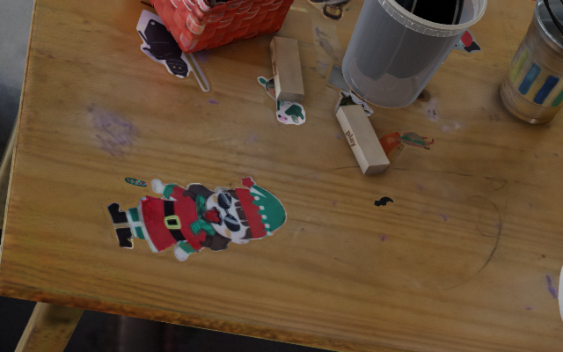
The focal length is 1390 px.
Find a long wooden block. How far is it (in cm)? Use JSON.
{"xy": [376, 157], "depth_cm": 134.4}
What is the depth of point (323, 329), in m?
1.216
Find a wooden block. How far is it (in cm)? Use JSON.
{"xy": [283, 68], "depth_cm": 138.0}
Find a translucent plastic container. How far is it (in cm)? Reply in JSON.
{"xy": [379, 52], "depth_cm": 135.2}
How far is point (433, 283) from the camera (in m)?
1.288
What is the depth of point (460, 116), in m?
1.439
